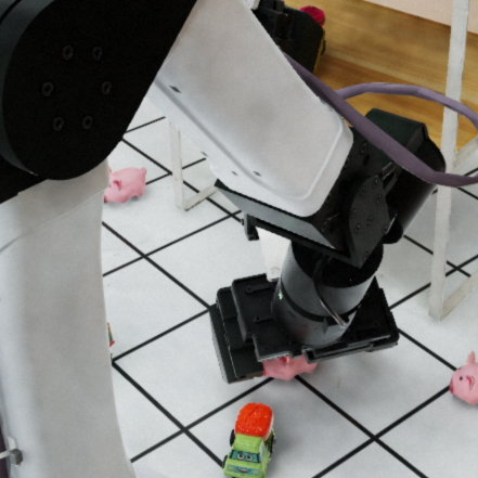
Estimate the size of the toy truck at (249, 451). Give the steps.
Physical size ≈ 5.3 cm
Endpoints: (242, 477), (263, 404)
Size in the image = √((263 - 242)² + (477 - 404)²) = 76 px
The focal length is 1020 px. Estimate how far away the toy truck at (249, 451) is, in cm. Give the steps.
Depth = focal length × physical size / size in the image = 1020 × 5.3 / 76 = 71.1 cm
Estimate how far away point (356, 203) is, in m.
0.55
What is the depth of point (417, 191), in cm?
64.8
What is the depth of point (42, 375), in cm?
40.4
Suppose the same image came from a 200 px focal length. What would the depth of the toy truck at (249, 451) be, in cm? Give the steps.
Depth = focal length × physical size / size in the image = 200 × 5.3 / 76 = 13.9 cm
